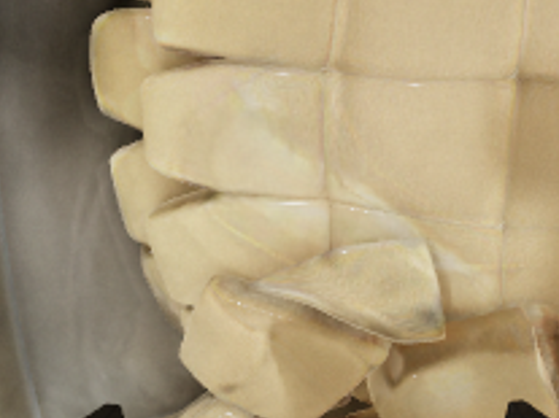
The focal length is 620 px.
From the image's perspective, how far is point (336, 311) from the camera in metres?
0.167

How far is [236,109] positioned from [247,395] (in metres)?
0.093

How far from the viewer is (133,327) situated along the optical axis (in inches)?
9.31

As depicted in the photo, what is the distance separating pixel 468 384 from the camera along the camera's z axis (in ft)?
0.549

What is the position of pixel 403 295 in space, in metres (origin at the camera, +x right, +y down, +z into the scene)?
(0.033, 0.023, 0.160)

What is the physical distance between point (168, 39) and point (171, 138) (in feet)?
0.093

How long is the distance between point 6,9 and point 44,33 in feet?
0.055

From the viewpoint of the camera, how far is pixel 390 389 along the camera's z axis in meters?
0.175

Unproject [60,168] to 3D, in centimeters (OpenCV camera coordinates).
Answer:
(-7.8, -1.4, 21.2)

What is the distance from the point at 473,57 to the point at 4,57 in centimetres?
15.5

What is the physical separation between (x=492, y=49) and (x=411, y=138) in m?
0.031

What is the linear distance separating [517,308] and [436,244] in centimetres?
3.4

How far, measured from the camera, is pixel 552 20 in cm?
13.9

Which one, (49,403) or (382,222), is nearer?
(382,222)

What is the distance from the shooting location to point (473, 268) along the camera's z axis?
0.167 m

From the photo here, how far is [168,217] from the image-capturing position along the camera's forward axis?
0.185m

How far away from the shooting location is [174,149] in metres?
0.175

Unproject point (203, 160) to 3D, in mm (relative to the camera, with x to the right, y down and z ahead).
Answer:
(-21, -14, 173)

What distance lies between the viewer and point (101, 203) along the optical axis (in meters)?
0.216
